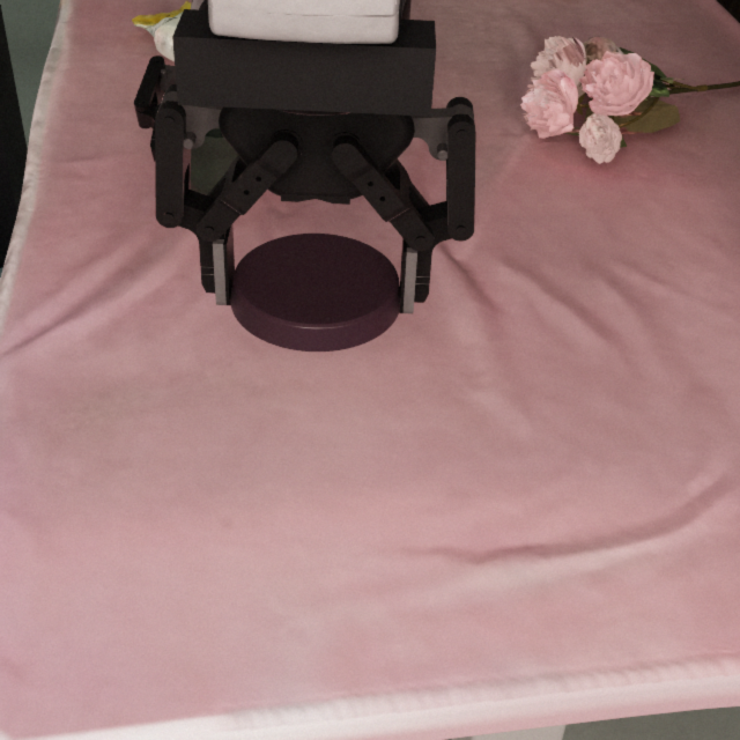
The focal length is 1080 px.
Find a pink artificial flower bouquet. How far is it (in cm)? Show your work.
Position in the image: (561, 80)
Opposite edges: (606, 162), (640, 57)
Size in pixels = √((640 − 606)² + (162 − 57)²) = 110 px
Actual size ≈ 9.0 cm
Depth = focal length × actual size / size in pixels = 1080 × 9.0 / 110 = 88.4 cm
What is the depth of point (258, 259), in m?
0.53
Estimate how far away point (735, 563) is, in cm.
58.7
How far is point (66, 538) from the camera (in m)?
0.58
